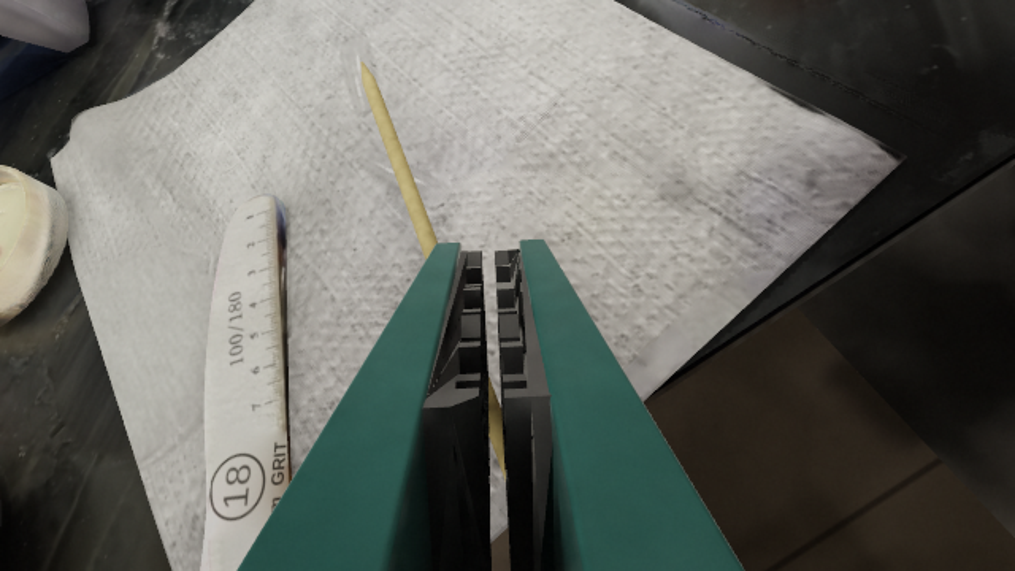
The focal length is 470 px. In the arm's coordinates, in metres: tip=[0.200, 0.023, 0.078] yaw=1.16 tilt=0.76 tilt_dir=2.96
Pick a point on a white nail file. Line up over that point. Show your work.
White nail file: pixel (243, 492)
Going straight down, the gripper lands at: (533, 361)
Error right in the image ≈ -0.077 m
Error up in the image ≈ -0.027 m
Image right, in the arm's axes = (cos(yaw), sin(yaw)) = (cos(1.16), sin(1.16)) = (0.399, 0.917)
Image up, in the arm's axes = (-sin(yaw), cos(yaw)) = (-0.917, 0.399)
Move = error right · image right + error up · image up = -0.077 · (0.399, 0.917) + (-0.027) · (-0.917, 0.399) = (-0.006, -0.081) m
New position = tip + move = (0.200, 0.023) + (-0.006, -0.081) = (0.194, -0.058) m
Distance to move = √((-0.006)² + (-0.081)²) = 0.081 m
Lined up already (within 0.02 m)? 0.081 ≥ 0.02, so no
